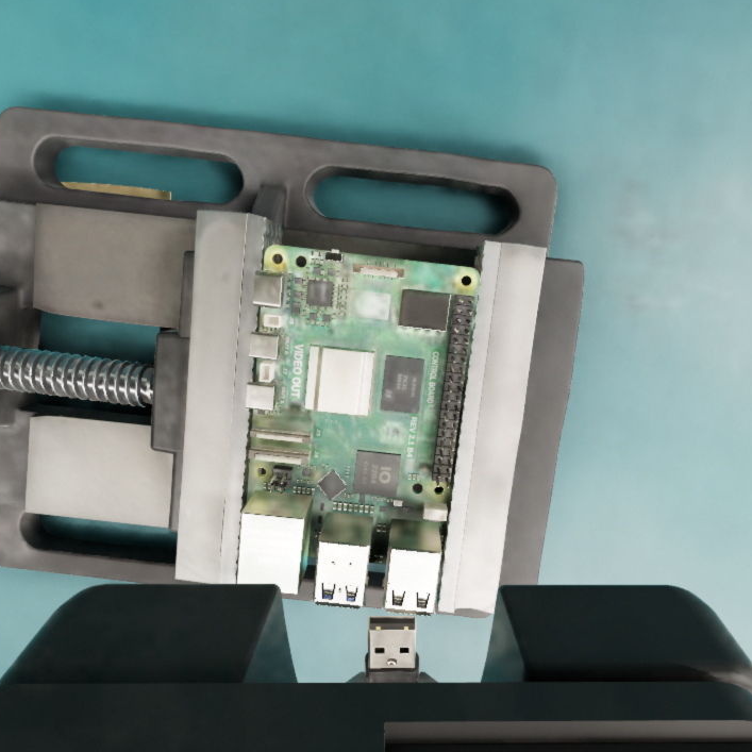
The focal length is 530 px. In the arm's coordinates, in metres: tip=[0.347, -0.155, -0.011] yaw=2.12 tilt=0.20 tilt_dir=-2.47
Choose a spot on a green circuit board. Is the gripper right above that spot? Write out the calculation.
Green circuit board: pixel (372, 423)
Spot straight below the gripper: (396, 566)
Error right in the image ≈ -0.005 m
Error up in the image ≈ 0.070 m
Image right, in the arm's axes = (cos(yaw), sin(yaw)) = (cos(2.12), sin(2.12)) = (-0.522, 0.853)
Image up, in the arm's axes = (-sin(yaw), cos(yaw)) = (-0.853, -0.522)
Move = error right × image right + error up × image up = -0.005 × (-0.522, 0.853) + 0.070 × (-0.853, -0.522) = (-0.057, -0.041) m
Goal = tip + move = (0.347, -0.155) + (-0.057, -0.041) = (0.290, -0.196) m
Length of the move = √((-0.057)² + (-0.041)²) = 0.070 m
Lined up (within 0.02 m)? 0.070 ≥ 0.02, so no
